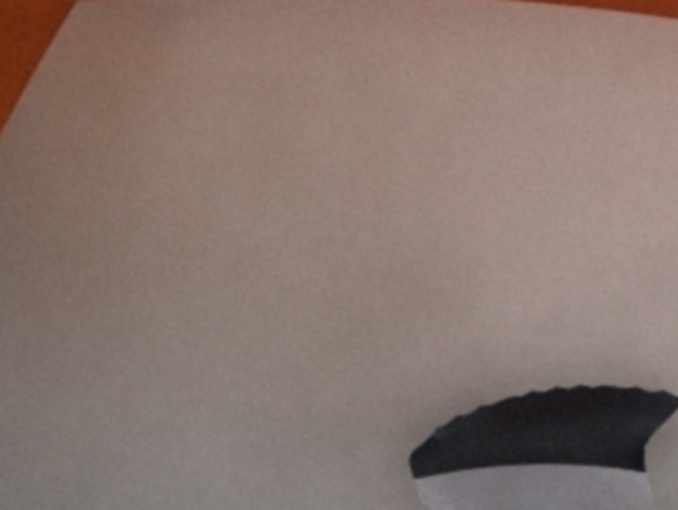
1. What is the depth value of the point at 409,315?
~17.1cm.
2. The point at 660,104 is how far from the point at 281,293?
~11.2cm.
3. What's the distance to the point at 641,203 from the camera position?
~17.0cm.
4. depth from camera for the point at 32,418
~18.4cm.
5. Tell me the distance from the camera to the point at 281,293.
~18.2cm.
6. what's the real distance the point at 409,315 to the point at 639,253
~5.7cm.
7. What depth does the camera see the point at 639,253 at?
~16.4cm.
